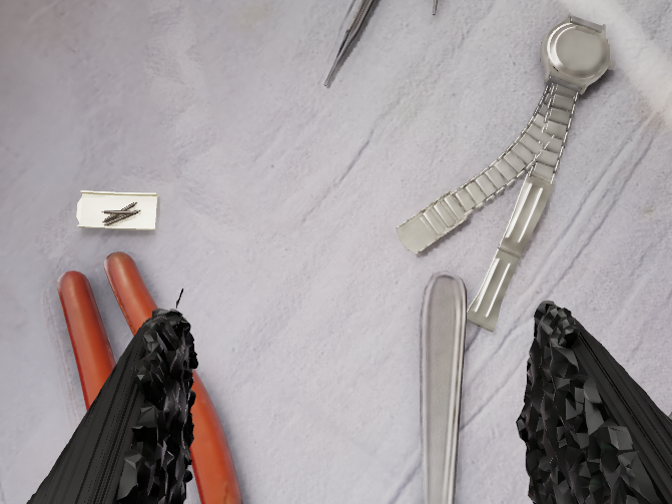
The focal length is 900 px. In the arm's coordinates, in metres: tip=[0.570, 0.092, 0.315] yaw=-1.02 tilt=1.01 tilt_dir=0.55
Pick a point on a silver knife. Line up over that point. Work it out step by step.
Silver knife: at (434, 404)
Where the gripper would land: (308, 392)
Gap right in the image ≈ 0.045 m
Gap up in the image ≈ -0.004 m
Image right, in the arm's axes = (cos(yaw), sin(yaw)) = (cos(-1.02), sin(-1.02)) = (0.523, -0.852)
Image up, in the arm's axes = (-sin(yaw), cos(yaw)) = (0.852, 0.523)
Move = gap right · image right + gap up · image up = 0.045 · (0.523, -0.852) + (-0.004) · (0.852, 0.523) = (0.020, -0.040) m
Target = tip + move = (0.570, 0.092) + (0.020, -0.040) = (0.590, 0.052) m
Length of the move = √(0.020² + (-0.040)²) = 0.045 m
Lined up to begin with (within 0.02 m)? 0.045 ≥ 0.02, so no
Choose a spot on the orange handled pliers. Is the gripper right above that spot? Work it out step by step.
Orange handled pliers: at (97, 372)
Where the gripper would land: (308, 392)
Gap right in the image ≈ -0.076 m
Gap up in the image ≈ 0.007 m
Image right, in the arm's axes = (cos(yaw), sin(yaw)) = (cos(-1.02), sin(-1.02)) = (0.523, -0.852)
Image up, in the arm's axes = (-sin(yaw), cos(yaw)) = (0.852, 0.523)
Move = gap right · image right + gap up · image up = -0.076 · (0.523, -0.852) + 0.007 · (0.852, 0.523) = (-0.034, 0.068) m
Target = tip + move = (0.570, 0.092) + (-0.034, 0.068) = (0.536, 0.160) m
Length of the move = √((-0.034)² + 0.068²) = 0.076 m
Lined up (within 0.02 m)? 0.076 ≥ 0.02, so no
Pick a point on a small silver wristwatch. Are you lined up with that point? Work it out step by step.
Small silver wristwatch: at (584, 47)
Where the gripper would land: (308, 392)
Gap right in the image ≈ 0.107 m
Gap up in the image ≈ 0.132 m
Image right, in the arm's axes = (cos(yaw), sin(yaw)) = (cos(-1.02), sin(-1.02)) = (0.523, -0.852)
Image up, in the arm's axes = (-sin(yaw), cos(yaw)) = (0.852, 0.523)
Move = gap right · image right + gap up · image up = 0.107 · (0.523, -0.852) + 0.132 · (0.852, 0.523) = (0.168, -0.022) m
Target = tip + move = (0.570, 0.092) + (0.168, -0.022) = (0.738, 0.070) m
Length of the move = √(0.168² + (-0.022)²) = 0.169 m
Lined up (within 0.02 m)? 0.169 ≥ 0.02, so no
